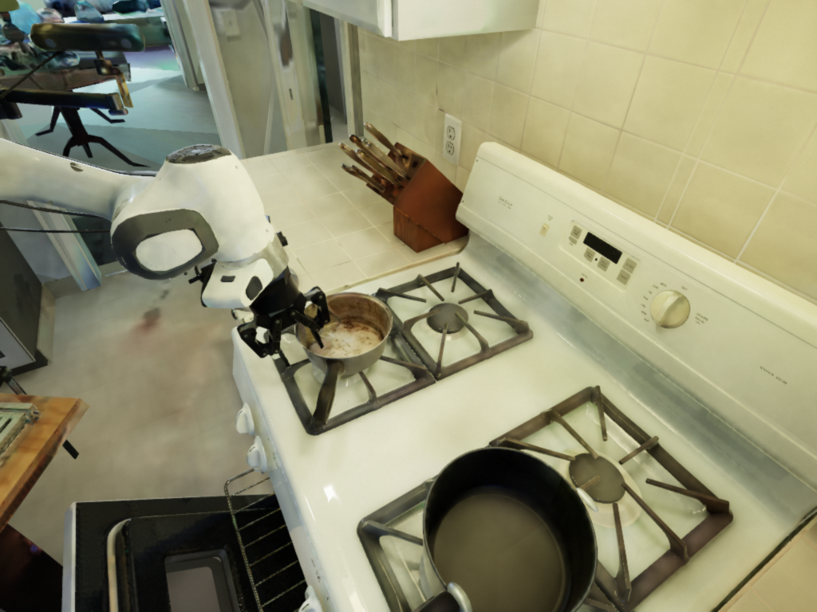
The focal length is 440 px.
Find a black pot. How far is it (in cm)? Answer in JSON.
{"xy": [472, 541], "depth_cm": 53.8}
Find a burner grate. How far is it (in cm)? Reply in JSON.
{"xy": [368, 539], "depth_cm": 56.3}
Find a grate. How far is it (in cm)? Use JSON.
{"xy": [656, 572], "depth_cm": 53.9}
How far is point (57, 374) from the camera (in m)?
1.945
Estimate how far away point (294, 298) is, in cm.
65.0
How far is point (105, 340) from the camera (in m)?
2.100
